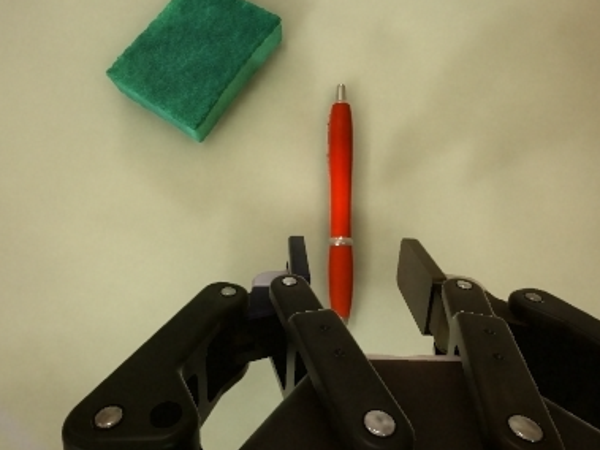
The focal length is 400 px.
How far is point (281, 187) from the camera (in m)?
0.222
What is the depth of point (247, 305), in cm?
11.4
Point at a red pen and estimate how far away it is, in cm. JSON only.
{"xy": [342, 228], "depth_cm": 20.5}
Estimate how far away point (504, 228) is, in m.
0.219
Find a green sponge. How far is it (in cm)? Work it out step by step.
Pixel: (184, 49)
Edges: (154, 19), (241, 86)
Size in the image = √((241 - 154)² + (86 - 19)²) = 110 px
Real size ≈ 5.9 cm
Depth = focal length × real size / size in the image = 400 × 5.9 / 110 = 21.5 cm
